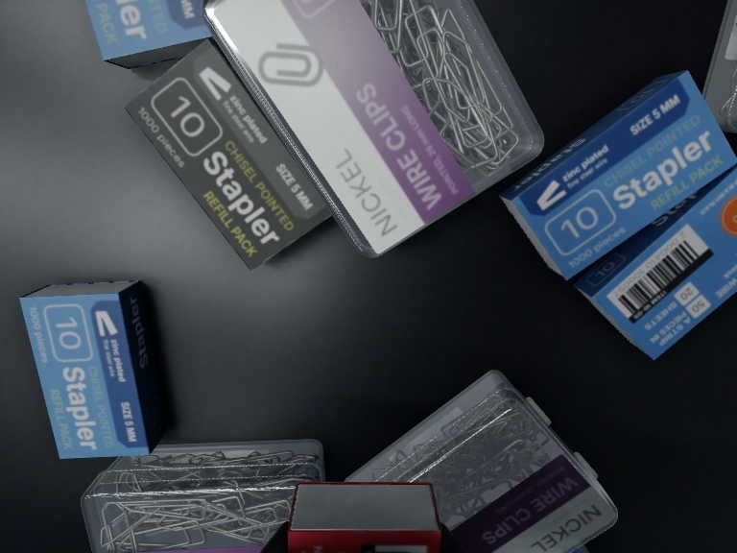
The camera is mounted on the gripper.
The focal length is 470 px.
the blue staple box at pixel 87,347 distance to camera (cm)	13.2
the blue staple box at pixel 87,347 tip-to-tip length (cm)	5.2
